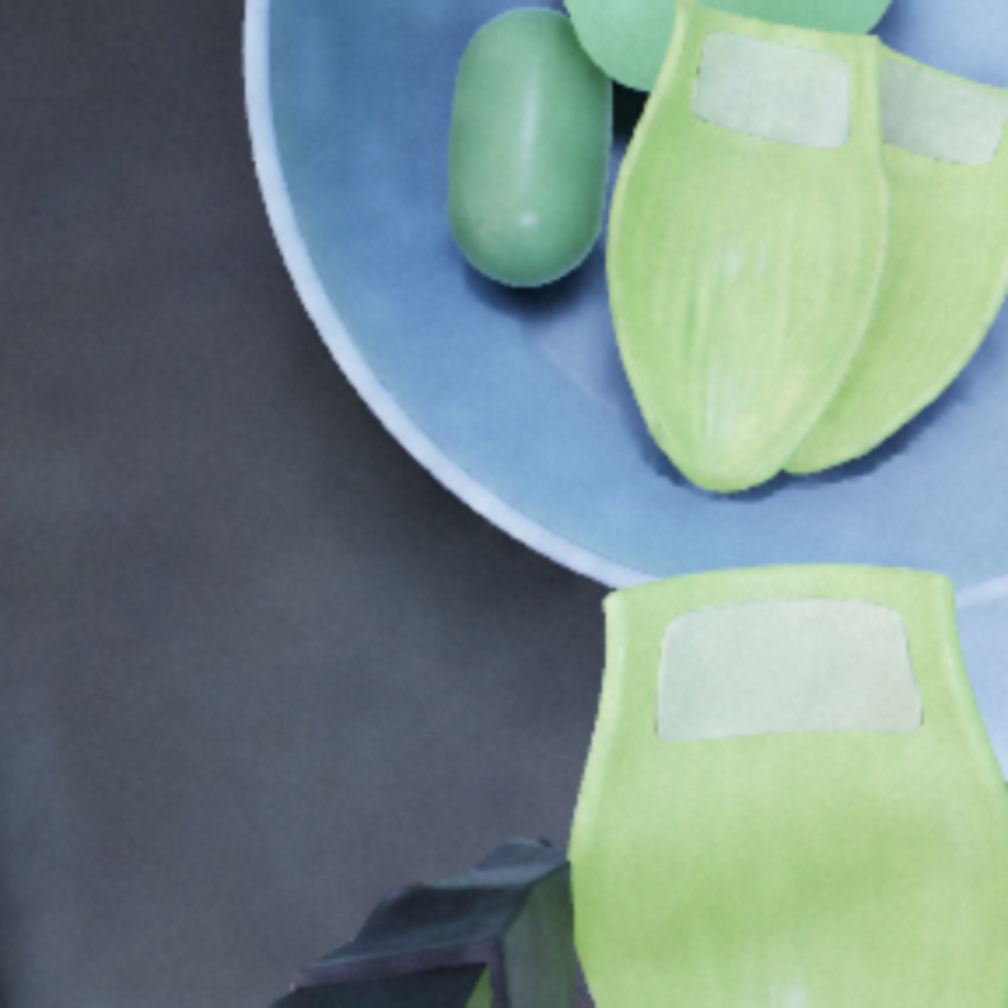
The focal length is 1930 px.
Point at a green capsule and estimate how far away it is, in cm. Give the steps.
Position in the image: (558, 145)
Edges: (448, 147), (609, 147)
Size in the image = 609 - 448 = 161 px
Actual size: about 1.9 cm
Distance = focal length * actual size / size in the image = 1930 * 1.9 / 161 = 22.8 cm
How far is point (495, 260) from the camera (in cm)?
23.4
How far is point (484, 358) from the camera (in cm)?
24.0
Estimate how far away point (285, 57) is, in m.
0.21
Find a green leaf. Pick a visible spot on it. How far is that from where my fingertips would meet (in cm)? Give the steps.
Where the fingertips would meet: at (785, 834), depth: about 14.7 cm
Green leaf: at (764, 341), depth: about 24.0 cm
Ahead = object depth - fingertip depth = 24.0 - 14.7 = 9.3 cm
Right of the fingertips: about 0.3 cm
Down from the fingertips: about -4.5 cm
Straight-line distance = sqrt(ahead^2 + right^2 + down^2) = sqrt(9.3^2 + 0.3^2 + (-4.5)^2) = 10.3 cm
